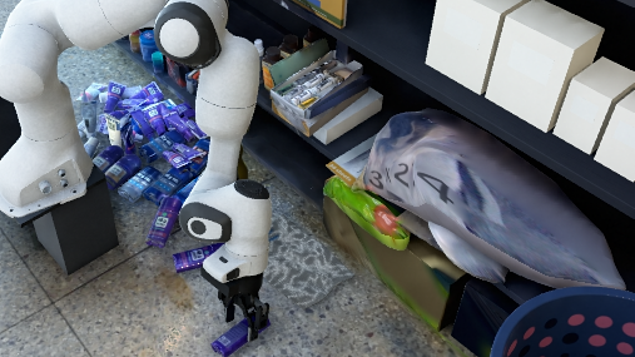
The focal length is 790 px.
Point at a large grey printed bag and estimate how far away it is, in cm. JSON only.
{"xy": [481, 206], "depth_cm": 147.1}
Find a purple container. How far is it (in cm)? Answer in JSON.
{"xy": [231, 338], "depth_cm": 163.7}
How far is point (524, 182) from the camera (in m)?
1.50
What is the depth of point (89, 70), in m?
2.40
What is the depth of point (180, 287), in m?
1.78
